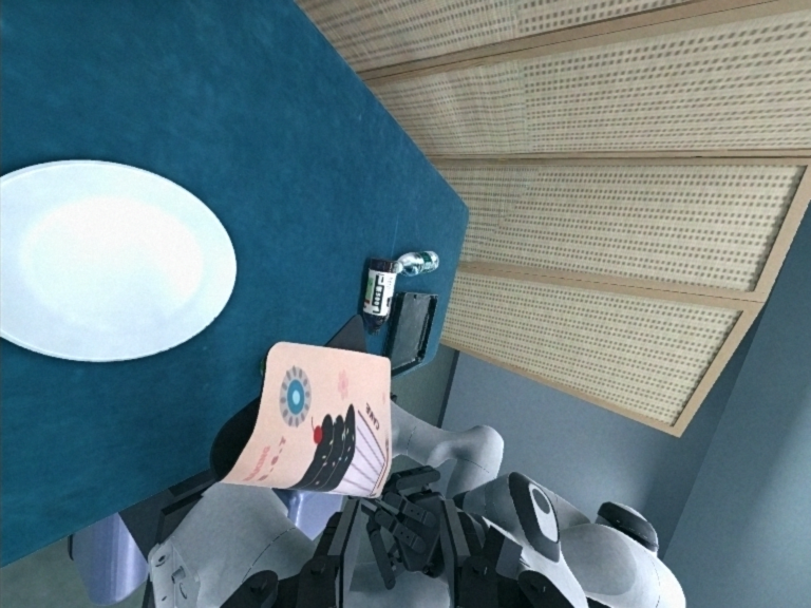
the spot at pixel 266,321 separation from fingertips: 403 mm
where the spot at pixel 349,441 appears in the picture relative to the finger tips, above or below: above
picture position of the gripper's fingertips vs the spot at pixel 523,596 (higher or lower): higher
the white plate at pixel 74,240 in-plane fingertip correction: 314 mm left; 183 mm up
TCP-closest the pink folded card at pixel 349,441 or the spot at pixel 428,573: the pink folded card
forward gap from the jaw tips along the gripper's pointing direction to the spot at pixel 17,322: 88 mm
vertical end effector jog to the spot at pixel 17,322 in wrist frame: 104 mm up
